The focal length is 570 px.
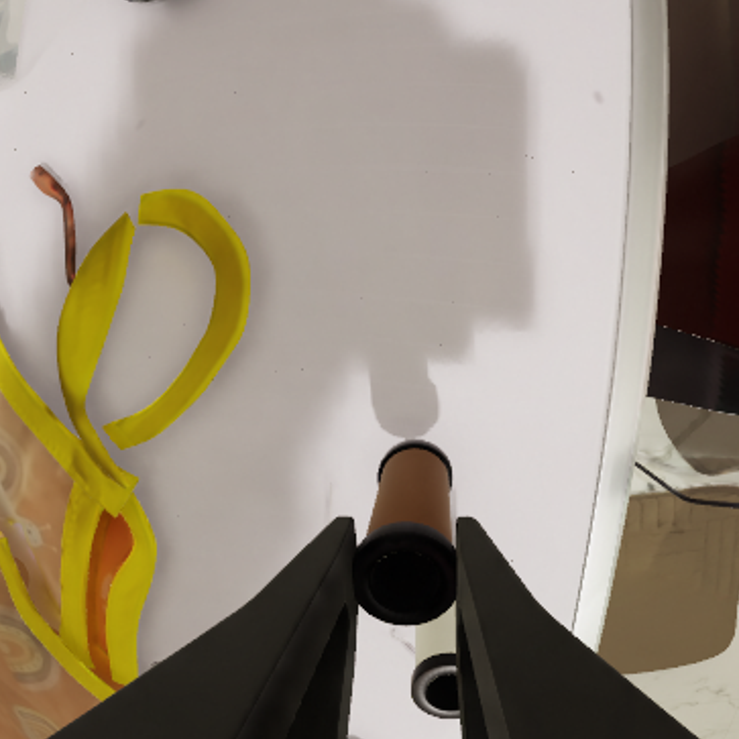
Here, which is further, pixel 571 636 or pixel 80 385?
pixel 80 385

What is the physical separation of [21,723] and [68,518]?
0.137 meters

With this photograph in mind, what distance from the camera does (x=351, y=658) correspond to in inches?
3.27

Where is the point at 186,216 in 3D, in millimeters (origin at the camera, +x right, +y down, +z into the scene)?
(-52, -44, 154)

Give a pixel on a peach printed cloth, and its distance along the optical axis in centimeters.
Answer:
[35, 530], 17.9 centimeters

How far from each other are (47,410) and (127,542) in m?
0.052

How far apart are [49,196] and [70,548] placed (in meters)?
0.116

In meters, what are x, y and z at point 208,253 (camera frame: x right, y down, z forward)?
(-0.045, -0.033, 0.156)

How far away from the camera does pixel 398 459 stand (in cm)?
13.0

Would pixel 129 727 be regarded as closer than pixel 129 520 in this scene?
Yes

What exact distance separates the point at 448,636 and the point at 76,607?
0.142 metres

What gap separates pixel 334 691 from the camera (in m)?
0.075

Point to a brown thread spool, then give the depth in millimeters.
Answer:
(420,544), 86 millimeters

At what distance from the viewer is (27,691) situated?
0.644 ft

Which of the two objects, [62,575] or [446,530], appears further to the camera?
[62,575]

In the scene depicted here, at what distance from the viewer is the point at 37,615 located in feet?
0.589

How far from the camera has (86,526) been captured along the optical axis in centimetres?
17.2

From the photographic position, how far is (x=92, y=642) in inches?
7.41

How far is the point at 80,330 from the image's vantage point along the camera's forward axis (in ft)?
0.532
